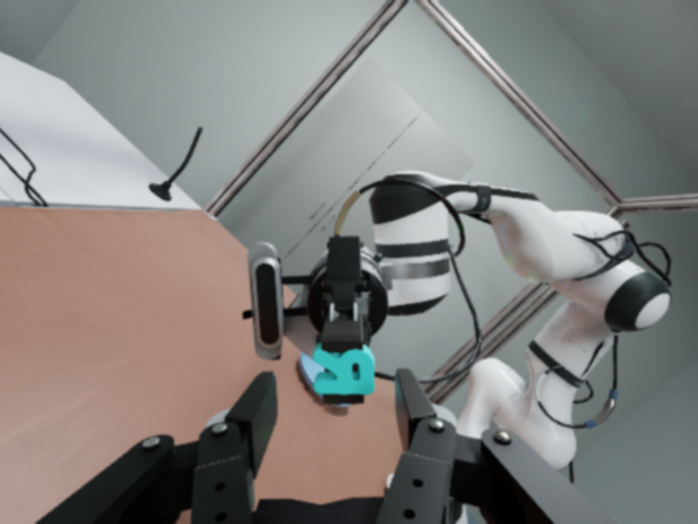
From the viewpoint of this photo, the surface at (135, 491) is 0.09 m away.
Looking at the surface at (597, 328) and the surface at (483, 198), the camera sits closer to the surface at (483, 198).
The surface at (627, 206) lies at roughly 1.27 m from the camera.
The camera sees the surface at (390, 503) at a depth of 0.08 m.
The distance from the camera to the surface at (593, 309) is 0.59 m.
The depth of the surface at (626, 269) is 0.56 m.
